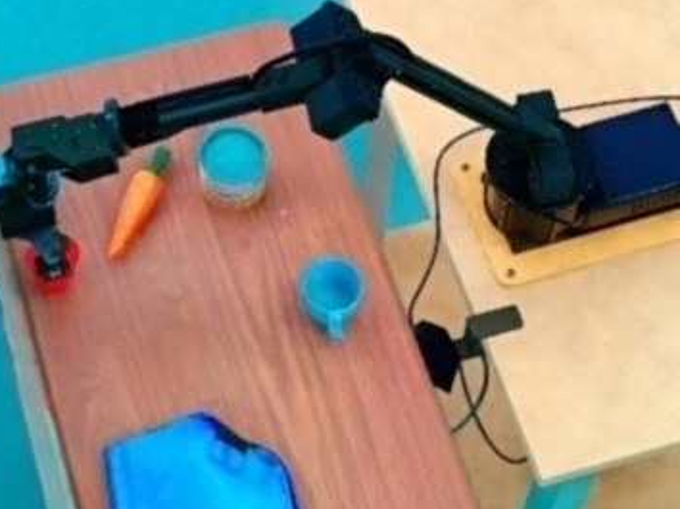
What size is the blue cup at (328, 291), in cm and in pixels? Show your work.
Actual size ~ 6.0 cm
Edge pixels: (315, 320), (344, 261)
Apparent size = sqrt((344 - 315)**2 + (320 - 261)**2) = 66 px
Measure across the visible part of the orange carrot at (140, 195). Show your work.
Actual size ~ 12.3 cm
Edge pixels: (109, 259), (165, 148)
Apparent size = sqrt((165 - 109)**2 + (259 - 148)**2) = 124 px
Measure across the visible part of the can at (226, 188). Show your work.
Actual size ~ 5.9 cm
Edge pixels: (202, 188), (264, 188)
Apparent size = 264 - 202 = 62 px
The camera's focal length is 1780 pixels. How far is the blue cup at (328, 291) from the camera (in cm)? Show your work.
Distance = focal length * actual size / apparent size = 1780 * 6.0 / 66 = 161.8 cm
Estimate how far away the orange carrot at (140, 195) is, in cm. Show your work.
Distance = focal length * actual size / apparent size = 1780 * 12.3 / 124 = 176.6 cm
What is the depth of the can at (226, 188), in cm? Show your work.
Distance = focal length * actual size / apparent size = 1780 * 5.9 / 62 = 169.4 cm
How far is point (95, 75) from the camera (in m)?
1.78
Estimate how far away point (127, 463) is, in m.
1.55
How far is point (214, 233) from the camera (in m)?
1.68
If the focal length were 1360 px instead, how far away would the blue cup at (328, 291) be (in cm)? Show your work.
Distance = focal length * actual size / apparent size = 1360 * 6.0 / 66 = 123.6 cm
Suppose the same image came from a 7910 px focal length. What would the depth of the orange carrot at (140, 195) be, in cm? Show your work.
Distance = focal length * actual size / apparent size = 7910 * 12.3 / 124 = 784.6 cm
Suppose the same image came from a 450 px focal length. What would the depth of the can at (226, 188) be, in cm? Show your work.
Distance = focal length * actual size / apparent size = 450 * 5.9 / 62 = 42.8 cm
